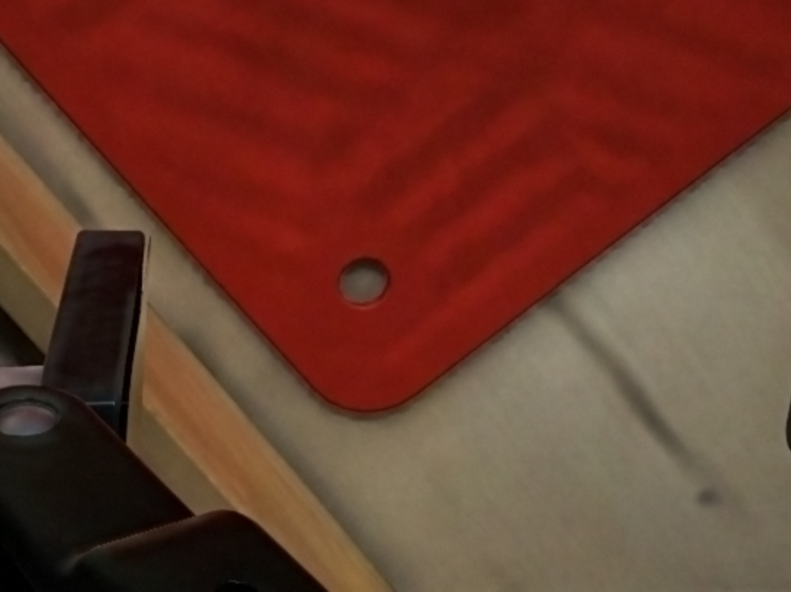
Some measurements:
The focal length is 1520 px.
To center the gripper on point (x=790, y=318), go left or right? right
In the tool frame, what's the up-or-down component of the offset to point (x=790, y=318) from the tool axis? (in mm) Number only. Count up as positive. -55
